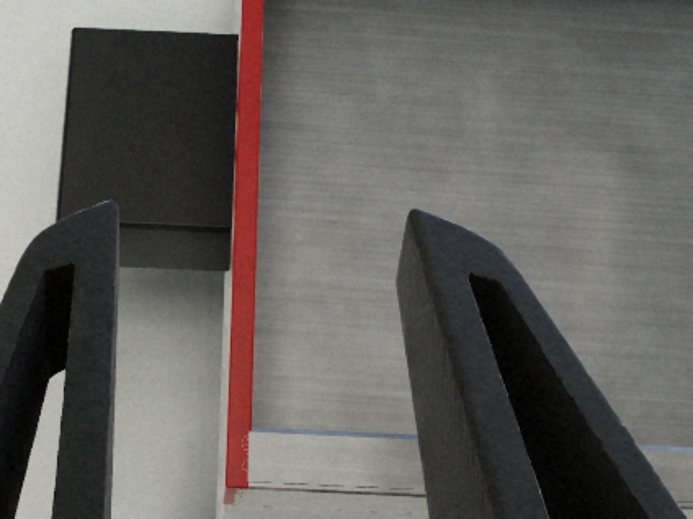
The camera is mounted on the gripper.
> From where this photo was taken, how far away is pixel (x=5, y=155)? Roughly is fine. Say it as you would aloud.
Twenty-five centimetres.
> what is distance of pixel (x=445, y=470) to the camera
Roughly is fine. Say it as you would aloud.
Eleven centimetres.
> Tell me the distance from the viewpoint to pixel (x=262, y=271). Roughly is fine. Say it as you would aloud.
Twenty-five centimetres.
> Need depth of pixel (x=183, y=46) from the camera. Roughly is fine. Say it as you would aloud.
Twenty-two centimetres.
